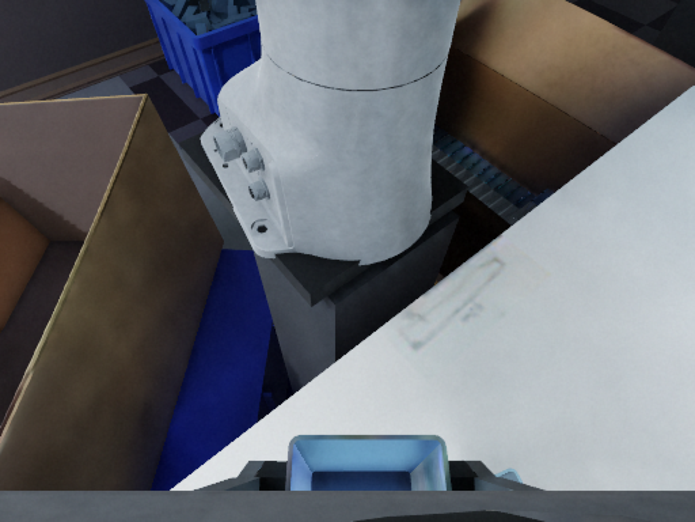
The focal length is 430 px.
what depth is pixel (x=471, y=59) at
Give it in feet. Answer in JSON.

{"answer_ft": 3.3}

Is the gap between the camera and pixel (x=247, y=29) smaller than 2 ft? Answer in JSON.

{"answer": false}

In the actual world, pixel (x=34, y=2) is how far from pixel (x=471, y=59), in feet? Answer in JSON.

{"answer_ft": 4.7}

